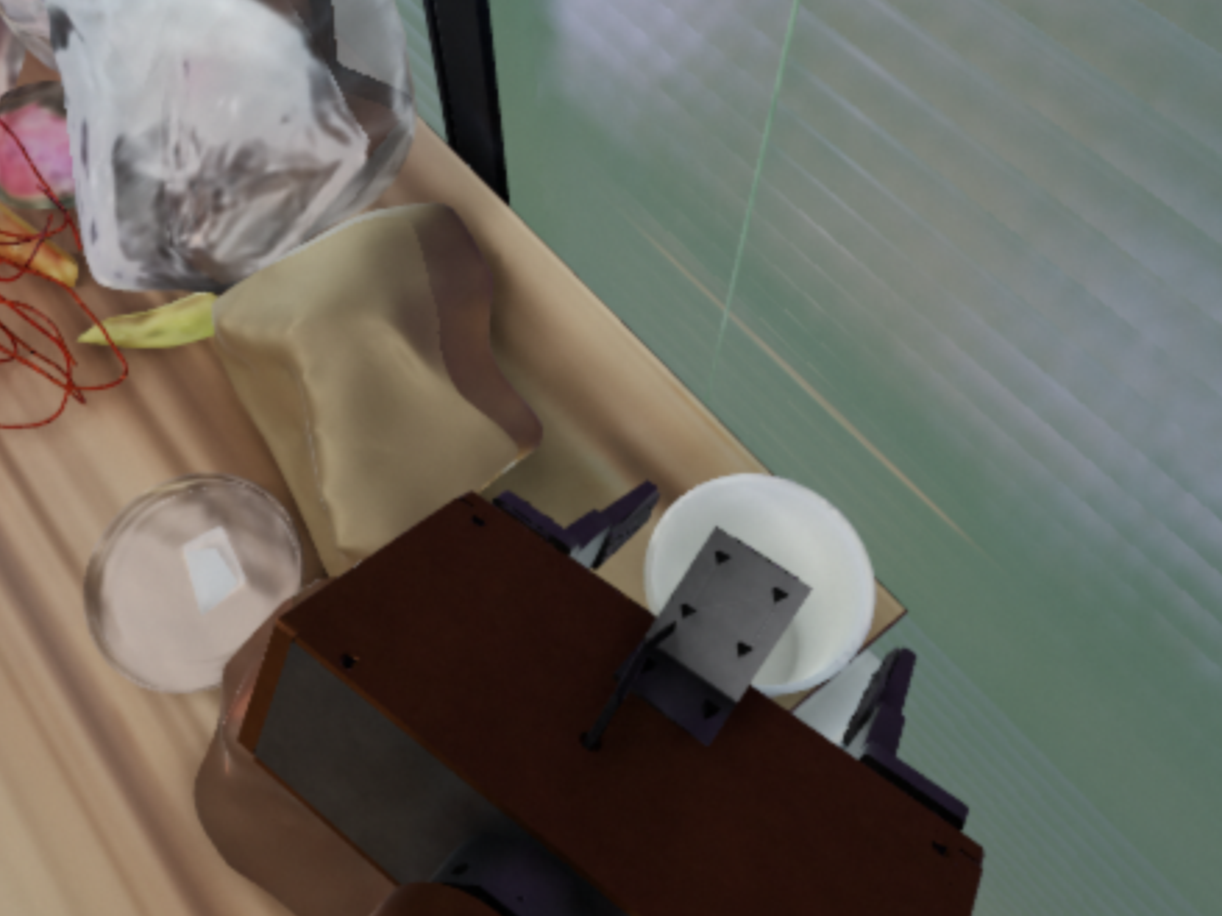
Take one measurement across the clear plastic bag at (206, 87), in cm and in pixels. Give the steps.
Actual size ~ 15.3 cm
Edge pixels: (67, 110), (408, 56)
Apparent size = sqrt((408 - 67)**2 + (110 - 56)**2) = 345 px
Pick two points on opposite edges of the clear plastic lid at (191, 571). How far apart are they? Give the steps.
Actual size ~ 9.2 cm
Edge pixels: (111, 666), (263, 487)
Apparent size = sqrt((263 - 111)**2 + (666 - 487)**2) = 235 px
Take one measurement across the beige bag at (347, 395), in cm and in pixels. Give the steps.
Actual size ~ 10.8 cm
Edge pixels: (264, 438), (489, 323)
Apparent size = sqrt((489 - 264)**2 + (438 - 323)**2) = 253 px
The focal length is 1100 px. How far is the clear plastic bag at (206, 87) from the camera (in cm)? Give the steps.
Distance = focal length * actual size / apparent size = 1100 * 15.3 / 345 = 48.8 cm
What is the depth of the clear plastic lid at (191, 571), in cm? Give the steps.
Distance = focal length * actual size / apparent size = 1100 * 9.2 / 235 = 43.1 cm
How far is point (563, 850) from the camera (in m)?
0.22
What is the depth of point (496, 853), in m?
0.22
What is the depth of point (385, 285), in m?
0.44
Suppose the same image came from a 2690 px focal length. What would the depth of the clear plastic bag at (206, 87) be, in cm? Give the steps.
Distance = focal length * actual size / apparent size = 2690 * 15.3 / 345 = 119.3 cm
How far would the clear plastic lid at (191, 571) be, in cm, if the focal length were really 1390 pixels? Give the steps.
Distance = focal length * actual size / apparent size = 1390 * 9.2 / 235 = 54.4 cm
